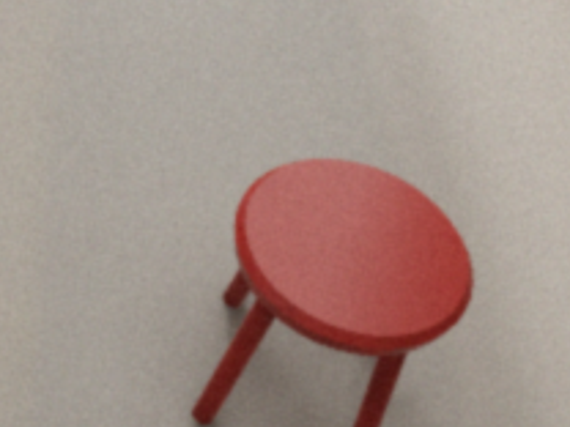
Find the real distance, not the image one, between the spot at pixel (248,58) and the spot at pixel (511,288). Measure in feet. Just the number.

1.9

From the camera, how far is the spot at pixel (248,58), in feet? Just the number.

6.1

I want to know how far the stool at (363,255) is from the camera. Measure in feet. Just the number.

4.0

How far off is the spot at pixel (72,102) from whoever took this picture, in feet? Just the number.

5.5

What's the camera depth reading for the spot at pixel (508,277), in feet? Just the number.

5.5

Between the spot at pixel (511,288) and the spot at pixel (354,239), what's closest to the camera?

spot at pixel (354,239)

